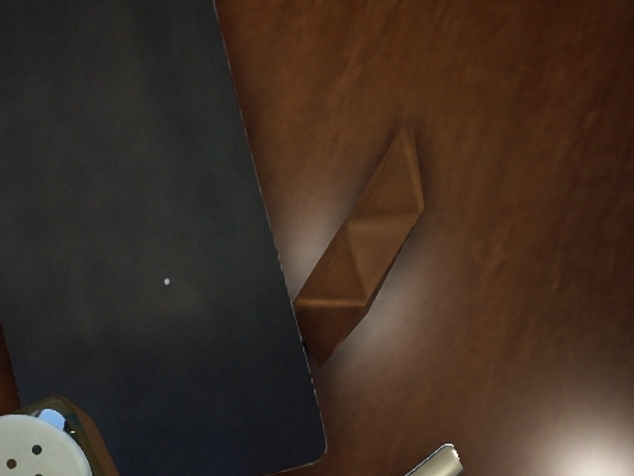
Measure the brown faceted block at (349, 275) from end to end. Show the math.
Actual size ≈ 7.5 cm
Opposite edges: (306, 344), (418, 165)
Apparent size = √((418 - 306)² + (344 - 165)²) = 211 px
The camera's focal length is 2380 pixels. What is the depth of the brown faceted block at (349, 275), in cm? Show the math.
Depth = focal length × actual size / apparent size = 2380 × 7.5 / 211 = 84.6 cm
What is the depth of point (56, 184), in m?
0.849
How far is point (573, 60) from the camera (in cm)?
85.2
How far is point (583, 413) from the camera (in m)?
0.837
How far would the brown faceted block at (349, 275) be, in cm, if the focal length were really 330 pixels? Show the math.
Depth = focal length × actual size / apparent size = 330 × 7.5 / 211 = 11.7 cm
